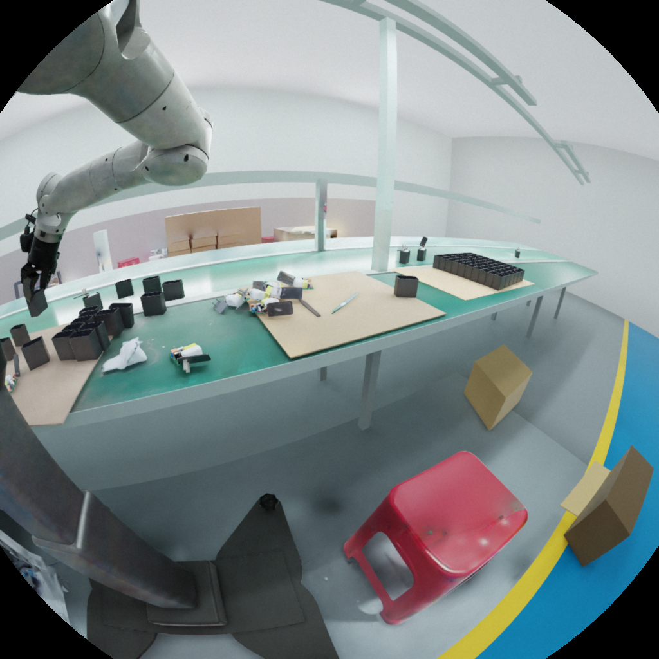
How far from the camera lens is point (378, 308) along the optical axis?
1.942 feet

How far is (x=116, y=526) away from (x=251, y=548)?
0.53 m

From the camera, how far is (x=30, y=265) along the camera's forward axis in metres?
0.31

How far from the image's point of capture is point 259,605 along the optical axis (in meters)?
0.46

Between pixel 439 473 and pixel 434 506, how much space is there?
0.09 metres

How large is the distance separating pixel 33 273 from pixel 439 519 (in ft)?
3.24

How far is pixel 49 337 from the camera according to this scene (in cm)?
41.7

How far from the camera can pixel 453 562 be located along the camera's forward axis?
330mm

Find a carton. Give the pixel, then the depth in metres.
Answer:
[586,493], 0.477 metres

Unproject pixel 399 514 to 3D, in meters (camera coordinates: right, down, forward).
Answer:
(0.141, 0.370, 0.443)

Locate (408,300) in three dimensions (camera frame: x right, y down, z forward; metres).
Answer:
(0.195, -0.070, 0.644)

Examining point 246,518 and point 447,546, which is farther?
point 246,518

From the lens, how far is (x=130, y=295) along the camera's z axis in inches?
27.16

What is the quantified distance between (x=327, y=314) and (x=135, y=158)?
465 mm

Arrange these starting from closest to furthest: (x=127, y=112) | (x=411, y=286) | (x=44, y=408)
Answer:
1. (x=127, y=112)
2. (x=44, y=408)
3. (x=411, y=286)

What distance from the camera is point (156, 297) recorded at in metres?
0.53

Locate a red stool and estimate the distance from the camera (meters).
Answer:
(455,514), 0.425 meters

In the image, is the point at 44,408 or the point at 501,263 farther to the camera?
the point at 501,263

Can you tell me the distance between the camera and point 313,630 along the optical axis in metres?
0.41
